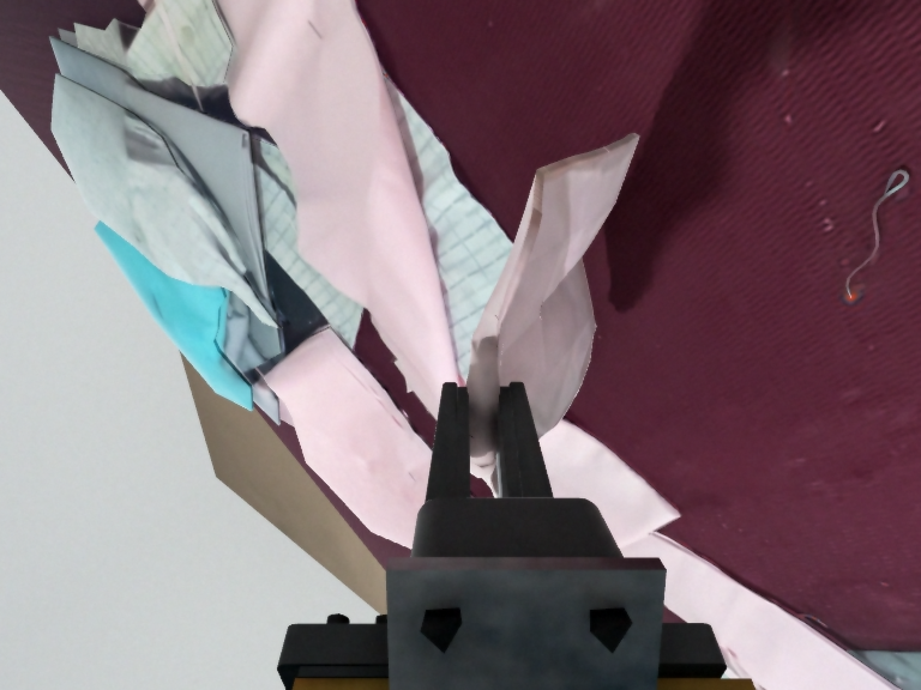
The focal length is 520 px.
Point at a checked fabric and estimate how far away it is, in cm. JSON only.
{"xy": [339, 304], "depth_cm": 42.3}
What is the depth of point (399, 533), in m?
0.533
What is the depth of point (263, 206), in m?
0.418
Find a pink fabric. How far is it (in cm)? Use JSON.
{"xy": [339, 439], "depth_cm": 49.8}
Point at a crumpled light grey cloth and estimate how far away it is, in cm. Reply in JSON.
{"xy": [179, 215], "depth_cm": 43.0}
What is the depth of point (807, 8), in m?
0.184
